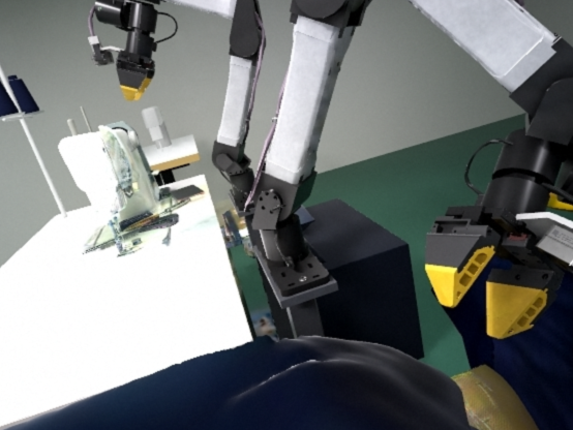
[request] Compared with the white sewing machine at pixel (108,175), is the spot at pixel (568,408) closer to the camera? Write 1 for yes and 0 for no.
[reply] 1
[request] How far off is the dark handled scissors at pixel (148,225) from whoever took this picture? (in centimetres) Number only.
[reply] 97.9
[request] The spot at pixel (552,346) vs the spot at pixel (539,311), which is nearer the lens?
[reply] spot at pixel (539,311)
